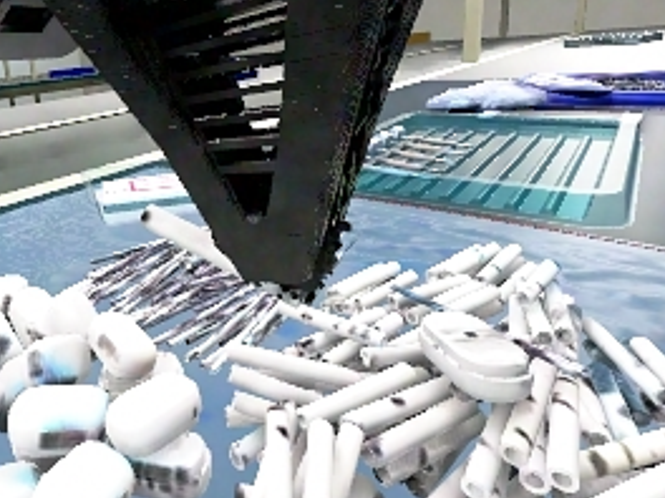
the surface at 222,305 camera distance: 239 mm
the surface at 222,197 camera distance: 91 mm
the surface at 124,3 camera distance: 74 mm
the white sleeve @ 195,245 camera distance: 105 mm
